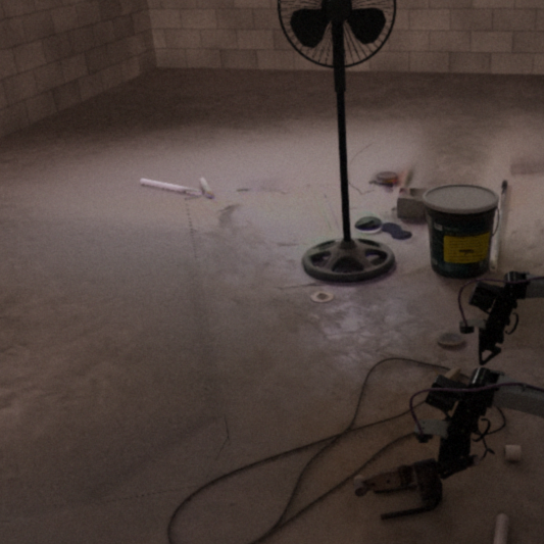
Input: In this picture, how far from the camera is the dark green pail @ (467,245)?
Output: 3.0 m
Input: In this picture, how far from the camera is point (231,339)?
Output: 2.9 m
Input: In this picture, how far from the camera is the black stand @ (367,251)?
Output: 3.3 m
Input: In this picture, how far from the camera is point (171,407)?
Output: 2.5 m
